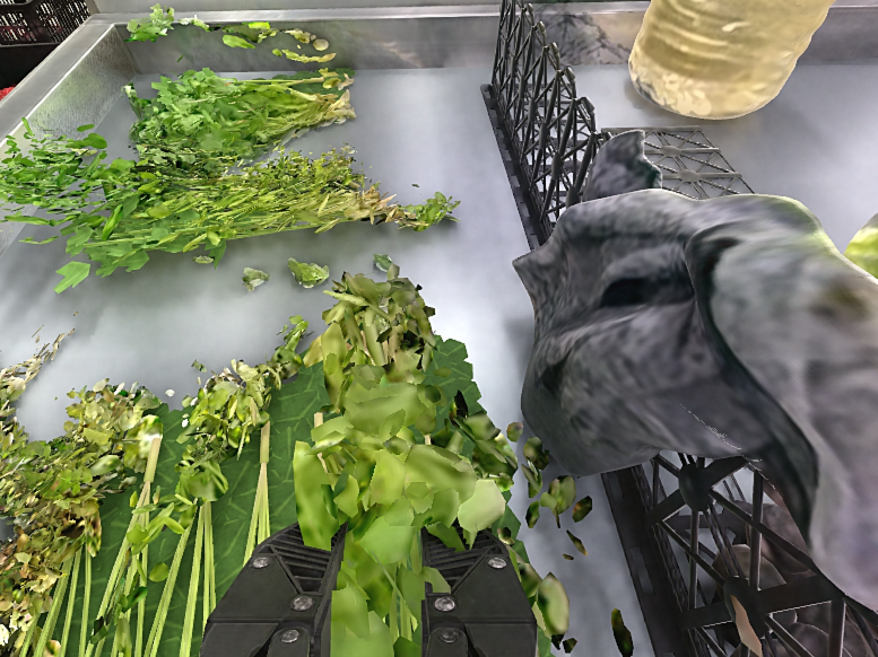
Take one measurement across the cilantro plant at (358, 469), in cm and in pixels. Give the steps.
Actual size: about 5.6 cm
Endpoints: (295, 484), (461, 445)
Size in the image = sqrt((461 - 295)^2 + (484 - 445)^2) = 171 px
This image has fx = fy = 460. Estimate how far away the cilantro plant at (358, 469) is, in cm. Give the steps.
Distance from the camera = focal length * actual size / size in the image = 460 * 5.6 / 171 = 15.1 cm
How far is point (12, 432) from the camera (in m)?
0.269
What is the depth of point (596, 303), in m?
0.223
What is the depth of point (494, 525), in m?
0.247
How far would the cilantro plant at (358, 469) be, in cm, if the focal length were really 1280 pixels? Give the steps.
Distance from the camera = focal length * actual size / size in the image = 1280 * 5.6 / 171 = 41.9 cm
